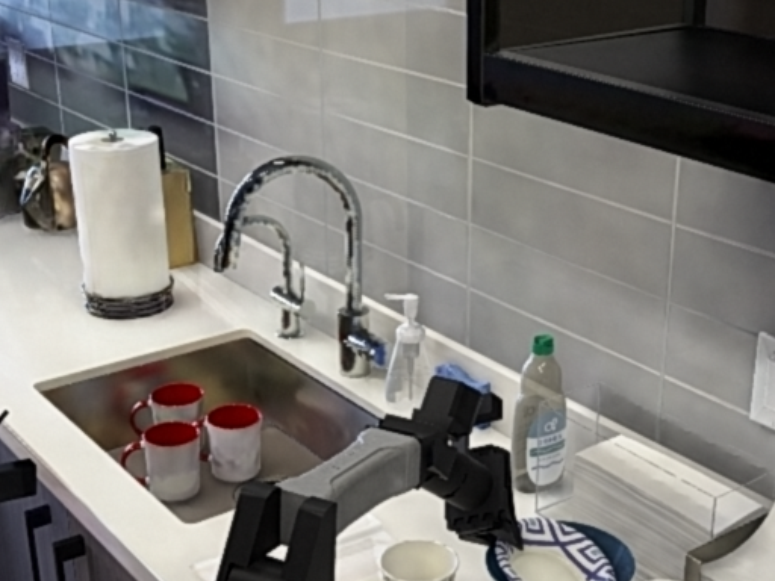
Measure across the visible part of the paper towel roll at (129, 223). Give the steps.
Actual span: about 15.7 cm
Edge pixels: (77, 228), (164, 220)
Apparent span = sqrt((164 - 77)^2 + (228 - 220)^2) = 87 px
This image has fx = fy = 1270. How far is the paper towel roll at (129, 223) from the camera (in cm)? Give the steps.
Distance from the camera = focal length * actual span / apparent span = 1270 * 15.7 / 87 = 229.2 cm
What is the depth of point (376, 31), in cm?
198.7
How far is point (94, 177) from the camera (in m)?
2.259
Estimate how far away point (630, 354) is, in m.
1.693
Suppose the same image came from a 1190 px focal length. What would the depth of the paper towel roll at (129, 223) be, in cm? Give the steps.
Distance from the camera = focal length * actual span / apparent span = 1190 * 15.7 / 87 = 214.7 cm
